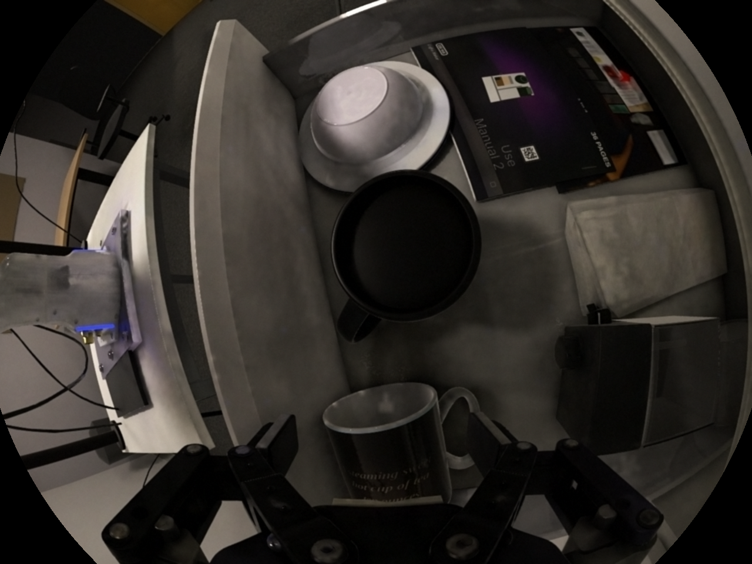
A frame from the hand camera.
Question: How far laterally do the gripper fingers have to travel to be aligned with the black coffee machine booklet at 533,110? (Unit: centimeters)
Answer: Looks like 14.8cm right.

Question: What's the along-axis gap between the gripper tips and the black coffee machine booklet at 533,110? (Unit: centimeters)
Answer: Roughly 4.9cm ahead of the tips.

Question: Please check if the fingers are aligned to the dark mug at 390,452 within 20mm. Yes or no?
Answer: no

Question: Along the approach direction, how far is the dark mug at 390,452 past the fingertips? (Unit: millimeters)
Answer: Around 19mm to go.

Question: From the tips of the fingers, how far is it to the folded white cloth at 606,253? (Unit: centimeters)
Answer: It measures 19.9cm.

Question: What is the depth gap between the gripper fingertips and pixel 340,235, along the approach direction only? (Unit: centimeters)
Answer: Estimated 2.4cm.

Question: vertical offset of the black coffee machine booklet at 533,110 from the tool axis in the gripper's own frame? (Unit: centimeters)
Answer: The gripper should go 24.3cm up.

